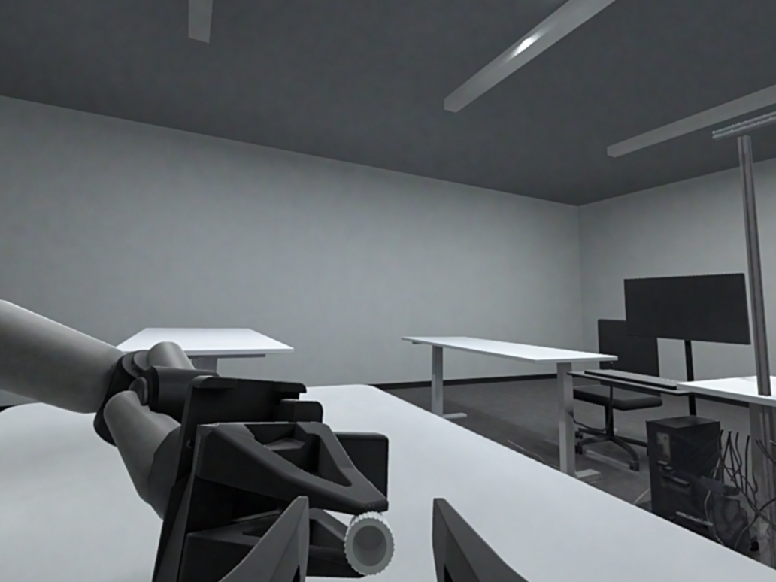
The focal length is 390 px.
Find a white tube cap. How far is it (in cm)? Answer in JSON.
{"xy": [368, 528], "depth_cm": 13.7}
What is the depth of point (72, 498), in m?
0.430
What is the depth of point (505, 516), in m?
0.419
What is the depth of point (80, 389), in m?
0.289
